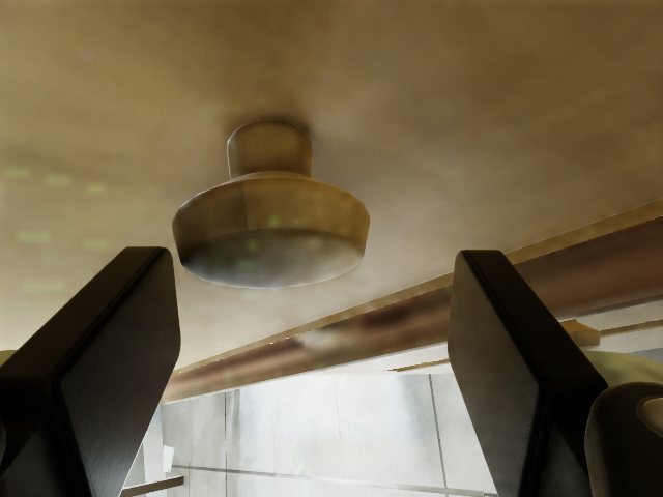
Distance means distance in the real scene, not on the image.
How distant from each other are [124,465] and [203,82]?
0.178 feet

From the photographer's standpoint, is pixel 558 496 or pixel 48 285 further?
pixel 48 285

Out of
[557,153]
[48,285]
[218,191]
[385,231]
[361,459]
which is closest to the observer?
[218,191]

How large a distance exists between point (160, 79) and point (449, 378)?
97.1cm

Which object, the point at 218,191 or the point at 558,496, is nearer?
the point at 558,496

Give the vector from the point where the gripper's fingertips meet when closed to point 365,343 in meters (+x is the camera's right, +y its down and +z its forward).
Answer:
(0.020, 0.040, 0.159)

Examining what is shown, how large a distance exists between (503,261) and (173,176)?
2.58 inches

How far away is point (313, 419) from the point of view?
1.289m

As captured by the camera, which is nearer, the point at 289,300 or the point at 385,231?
the point at 385,231

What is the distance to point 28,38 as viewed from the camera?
62 millimetres

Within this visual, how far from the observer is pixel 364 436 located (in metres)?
1.130

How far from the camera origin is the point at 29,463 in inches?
1.78

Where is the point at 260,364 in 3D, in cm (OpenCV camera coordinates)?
(-4.8, 7.9, 32.6)

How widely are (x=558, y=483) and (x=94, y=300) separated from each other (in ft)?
0.187

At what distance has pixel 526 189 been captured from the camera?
118 millimetres

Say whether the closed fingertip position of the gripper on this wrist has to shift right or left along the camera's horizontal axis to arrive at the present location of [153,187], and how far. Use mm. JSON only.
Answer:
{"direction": "left", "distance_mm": 34}

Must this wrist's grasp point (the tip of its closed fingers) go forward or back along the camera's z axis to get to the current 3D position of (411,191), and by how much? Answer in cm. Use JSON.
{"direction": "forward", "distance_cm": 2.7}

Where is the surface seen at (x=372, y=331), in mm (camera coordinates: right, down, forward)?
(21, 42, 243)

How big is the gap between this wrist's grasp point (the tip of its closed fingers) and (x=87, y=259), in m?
0.085

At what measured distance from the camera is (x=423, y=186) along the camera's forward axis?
11.2cm

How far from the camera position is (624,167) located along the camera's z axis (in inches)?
4.36

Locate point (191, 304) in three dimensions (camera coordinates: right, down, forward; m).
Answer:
(-0.058, 0.023, 0.199)

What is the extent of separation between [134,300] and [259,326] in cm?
19.2

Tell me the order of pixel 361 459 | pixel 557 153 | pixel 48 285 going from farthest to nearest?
1. pixel 361 459
2. pixel 48 285
3. pixel 557 153

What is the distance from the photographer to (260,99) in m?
0.077

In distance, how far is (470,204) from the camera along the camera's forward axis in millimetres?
124

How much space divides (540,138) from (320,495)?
1.306 meters
